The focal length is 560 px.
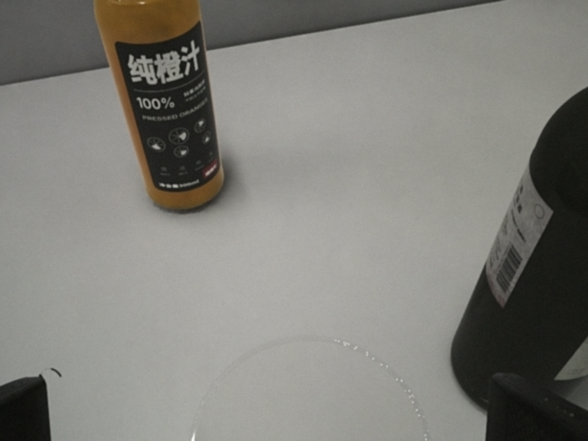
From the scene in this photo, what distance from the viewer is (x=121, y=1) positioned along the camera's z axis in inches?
10.28

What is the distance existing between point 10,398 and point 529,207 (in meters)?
0.16

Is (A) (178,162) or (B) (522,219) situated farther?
(A) (178,162)

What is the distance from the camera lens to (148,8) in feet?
0.86

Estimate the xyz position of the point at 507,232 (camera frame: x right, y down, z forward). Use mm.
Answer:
(80, 4, 210)

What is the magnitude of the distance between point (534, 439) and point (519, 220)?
0.11m

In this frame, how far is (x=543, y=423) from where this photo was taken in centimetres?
9.9

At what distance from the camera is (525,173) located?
19.7cm

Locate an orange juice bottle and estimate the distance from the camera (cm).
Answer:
(187,158), 33.2 cm

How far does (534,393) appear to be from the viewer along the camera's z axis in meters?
0.11

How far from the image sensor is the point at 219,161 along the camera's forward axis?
1.186 feet

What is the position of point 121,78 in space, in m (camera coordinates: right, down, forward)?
(-0.091, -0.075, 0.293)

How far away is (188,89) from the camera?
0.30 meters

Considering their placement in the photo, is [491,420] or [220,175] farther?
[220,175]

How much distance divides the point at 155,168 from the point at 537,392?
0.27m

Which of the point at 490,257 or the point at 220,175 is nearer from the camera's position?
the point at 490,257

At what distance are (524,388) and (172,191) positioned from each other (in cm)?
27.2

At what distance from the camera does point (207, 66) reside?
31.1 centimetres
